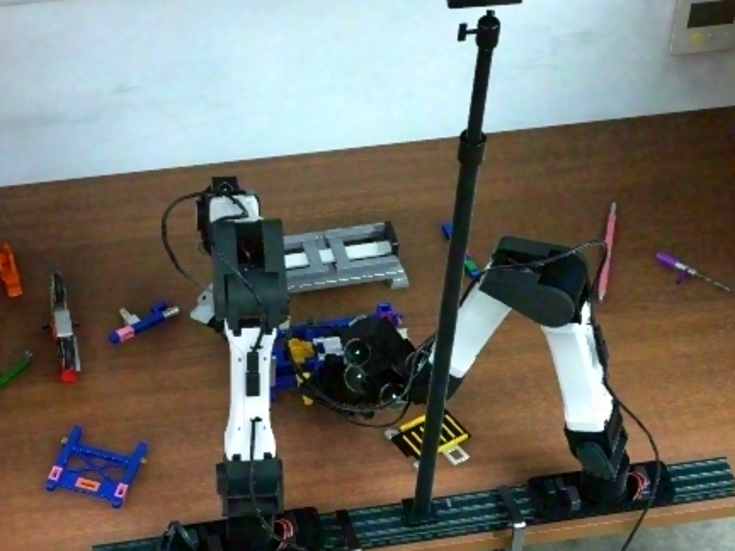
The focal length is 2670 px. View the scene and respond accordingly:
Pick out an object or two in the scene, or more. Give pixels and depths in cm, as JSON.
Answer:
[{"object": "post", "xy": [125, 332], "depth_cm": 388.1}, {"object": "motorbike", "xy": [58, 312], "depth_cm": 384.1}]

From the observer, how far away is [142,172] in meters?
4.146

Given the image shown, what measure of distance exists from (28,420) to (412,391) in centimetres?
55.7

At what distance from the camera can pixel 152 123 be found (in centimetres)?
408.4

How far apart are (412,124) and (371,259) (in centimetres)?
31.8

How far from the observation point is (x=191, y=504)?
12.055 feet

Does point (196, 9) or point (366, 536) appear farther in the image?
point (196, 9)

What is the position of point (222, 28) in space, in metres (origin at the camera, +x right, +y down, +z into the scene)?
(-0.217, -0.369, 3.983)

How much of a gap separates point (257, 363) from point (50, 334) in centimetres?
55.5

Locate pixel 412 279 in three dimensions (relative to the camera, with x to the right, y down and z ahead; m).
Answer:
(0.068, 0.006, 4.014)

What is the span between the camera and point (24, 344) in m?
3.870

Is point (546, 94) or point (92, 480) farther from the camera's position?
point (546, 94)

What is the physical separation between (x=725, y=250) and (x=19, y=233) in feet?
3.533

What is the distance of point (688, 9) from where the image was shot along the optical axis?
4148 millimetres

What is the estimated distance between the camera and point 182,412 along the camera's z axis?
3.795 meters

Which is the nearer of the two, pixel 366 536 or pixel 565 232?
pixel 366 536

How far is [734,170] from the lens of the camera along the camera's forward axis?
4.236m

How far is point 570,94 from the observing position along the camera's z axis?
13.932 feet
